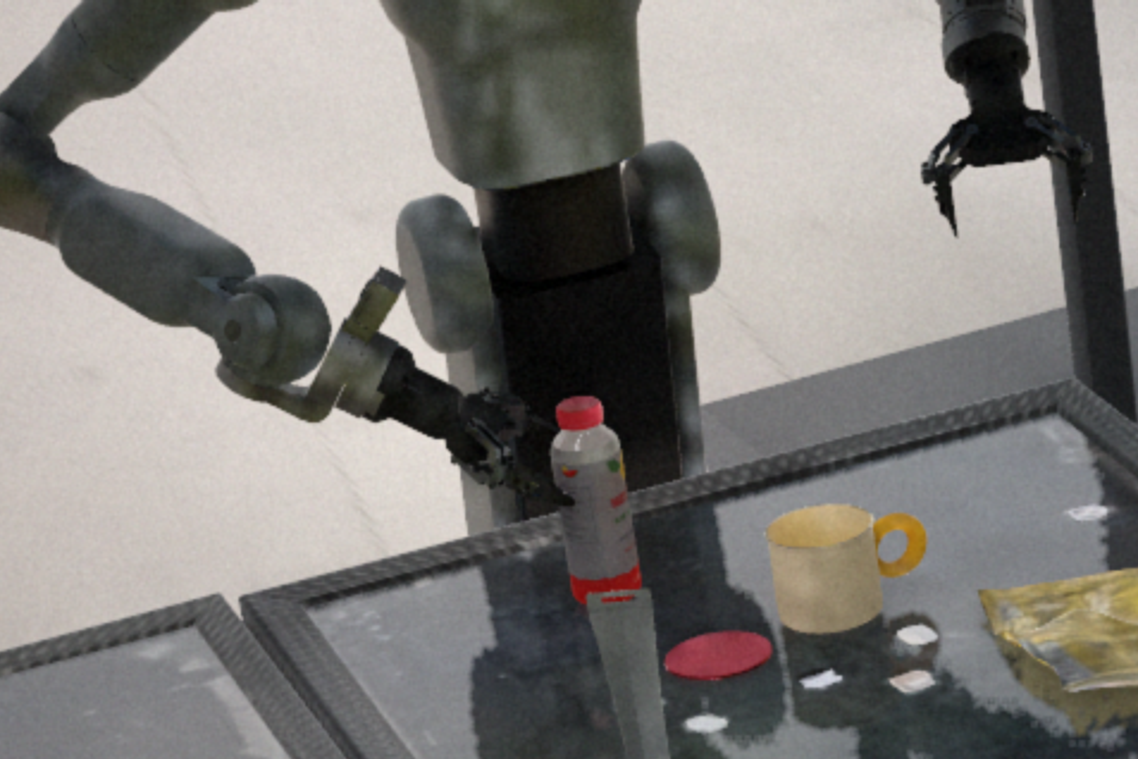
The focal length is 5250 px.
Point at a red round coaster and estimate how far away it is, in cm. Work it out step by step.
Position in the image: (695, 664)
Edges: (665, 662), (772, 649)
Size in pixels = √((772 − 665)² + (662 − 649)²) = 108 px
Physical size ≈ 9.0 cm
Distance = focal length × physical size / size in pixels = 5250 × 9.0 / 108 = 437.5 cm
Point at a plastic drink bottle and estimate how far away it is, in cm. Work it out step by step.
Position in the image: (590, 454)
Edges: (561, 518), (629, 508)
Size in pixels = √((629 − 561)² + (518 − 508)²) = 69 px
Physical size ≈ 5.9 cm
Distance = focal length × physical size / size in pixels = 5250 × 5.9 / 69 = 448.9 cm
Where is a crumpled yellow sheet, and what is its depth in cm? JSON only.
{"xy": [1079, 626], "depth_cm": 429.8}
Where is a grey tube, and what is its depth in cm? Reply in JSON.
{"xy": [642, 726], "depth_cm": 415.5}
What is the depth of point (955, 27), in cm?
461.5
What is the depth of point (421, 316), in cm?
470.4
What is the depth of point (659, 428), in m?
4.777
